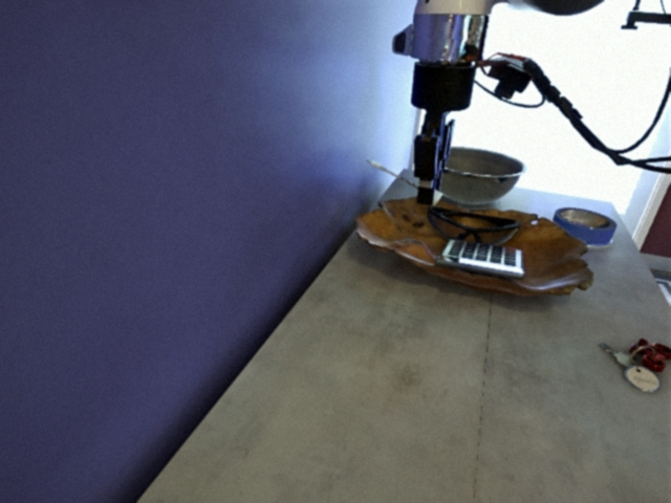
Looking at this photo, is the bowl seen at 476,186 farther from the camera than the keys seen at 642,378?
yes
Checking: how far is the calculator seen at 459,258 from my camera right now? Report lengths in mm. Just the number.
563
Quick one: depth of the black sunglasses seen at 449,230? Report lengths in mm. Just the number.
641
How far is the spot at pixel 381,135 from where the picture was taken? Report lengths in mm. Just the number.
867
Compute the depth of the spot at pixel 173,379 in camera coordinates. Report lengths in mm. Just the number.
330
